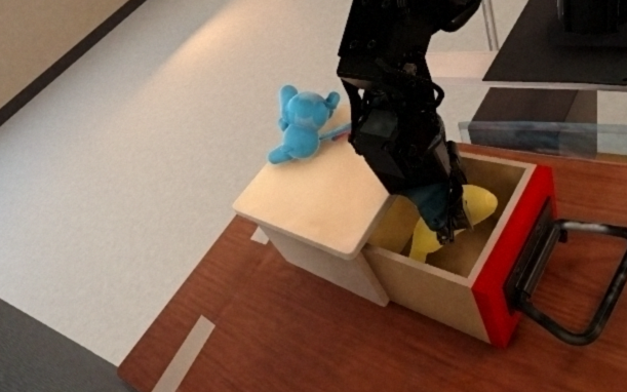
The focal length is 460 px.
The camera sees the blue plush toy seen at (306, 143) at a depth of 417 millimeters.
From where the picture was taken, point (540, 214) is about 339 millimeters away.
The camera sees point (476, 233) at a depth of 421 millimeters.
